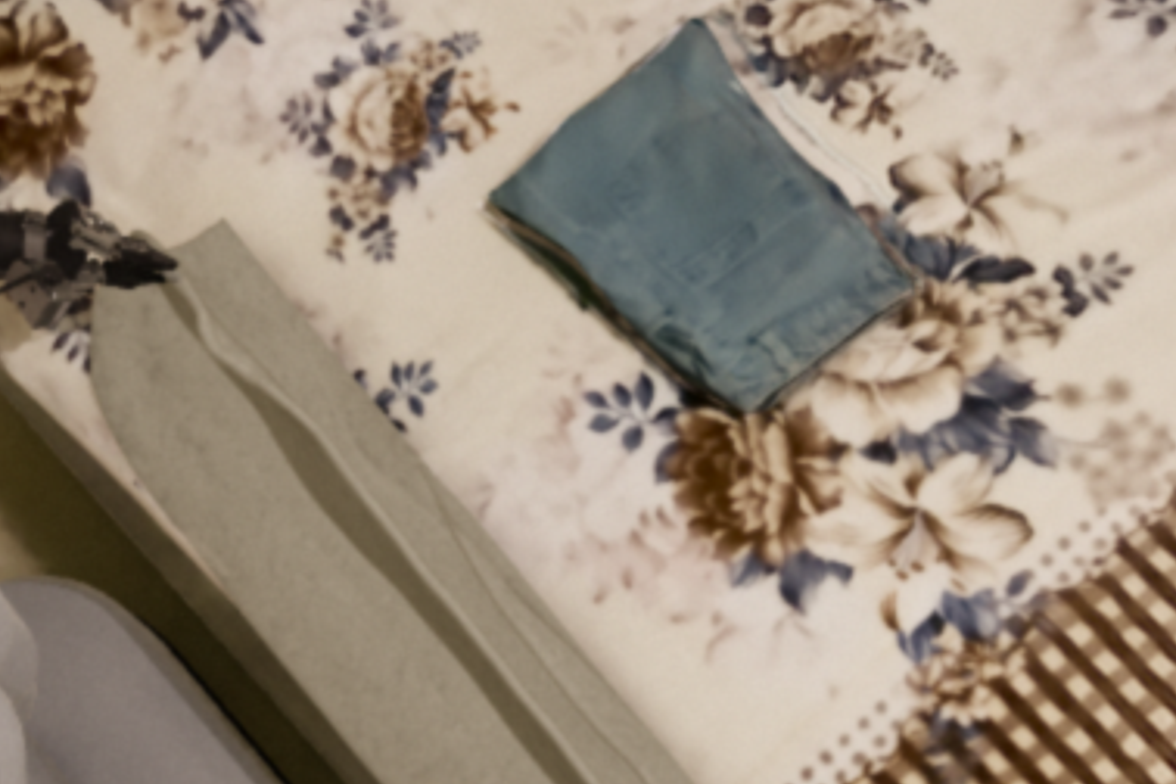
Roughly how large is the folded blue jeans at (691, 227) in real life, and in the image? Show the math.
Real span ≈ 31.8 cm
Opposite edges: (590, 103), (807, 369)
Span in the image = sqrt((807 - 590)^2 + (369 - 103)^2) = 343 px
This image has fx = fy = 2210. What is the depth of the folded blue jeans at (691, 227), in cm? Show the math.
Distance from the camera = focal length * real span / span in the image = 2210 * 31.8 / 343 = 204.9 cm
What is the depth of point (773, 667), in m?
1.83
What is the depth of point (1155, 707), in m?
1.76
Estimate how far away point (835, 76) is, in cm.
201.0
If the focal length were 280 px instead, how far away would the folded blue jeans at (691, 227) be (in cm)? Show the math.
Distance from the camera = focal length * real span / span in the image = 280 * 31.8 / 343 = 26.0 cm
